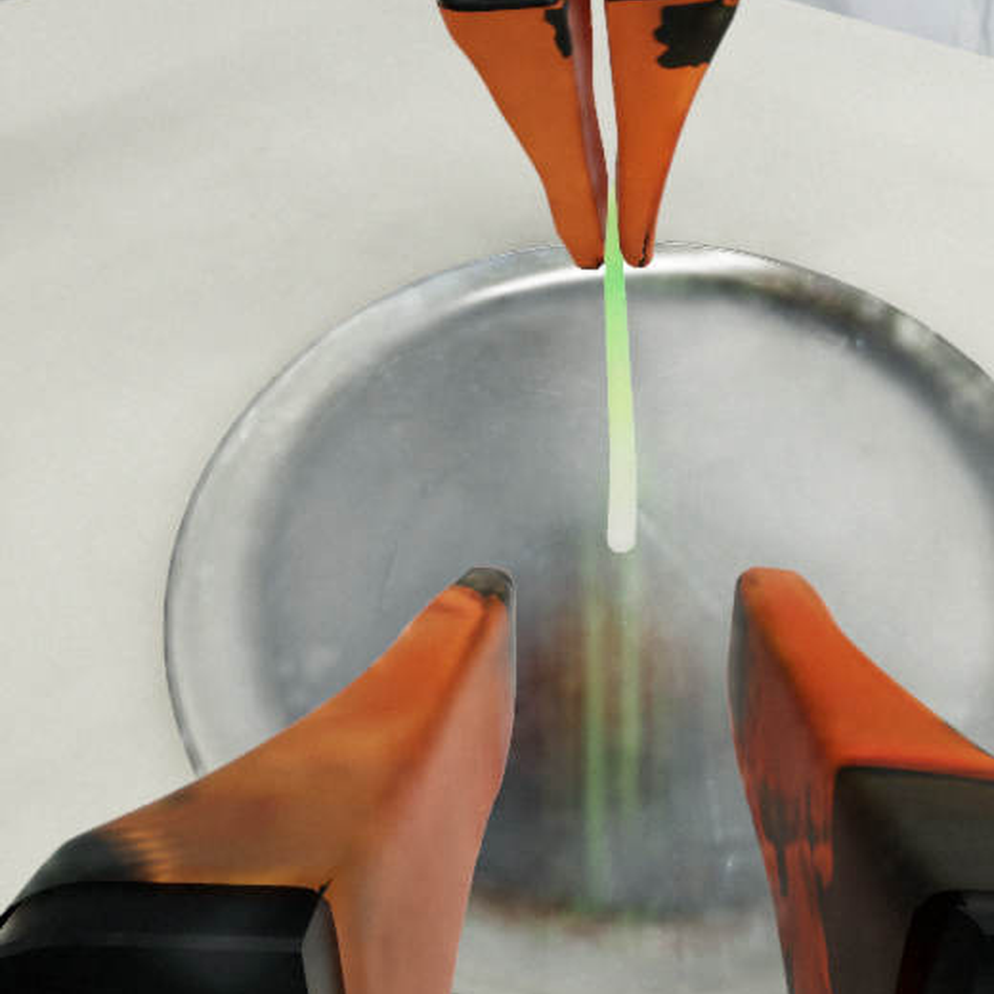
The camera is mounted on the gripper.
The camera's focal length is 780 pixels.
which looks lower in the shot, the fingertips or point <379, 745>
Point <379, 745>.
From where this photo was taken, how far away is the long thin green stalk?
Approximately 0.157 m.
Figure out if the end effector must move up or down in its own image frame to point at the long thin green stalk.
Up.
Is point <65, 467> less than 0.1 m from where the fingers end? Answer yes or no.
No.
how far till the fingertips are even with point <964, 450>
Approximately 0.139 m.
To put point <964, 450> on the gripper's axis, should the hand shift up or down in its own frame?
Down.
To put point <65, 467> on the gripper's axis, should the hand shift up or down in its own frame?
Down.
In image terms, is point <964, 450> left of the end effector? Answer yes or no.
No.
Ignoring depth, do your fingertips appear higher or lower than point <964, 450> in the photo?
Lower.
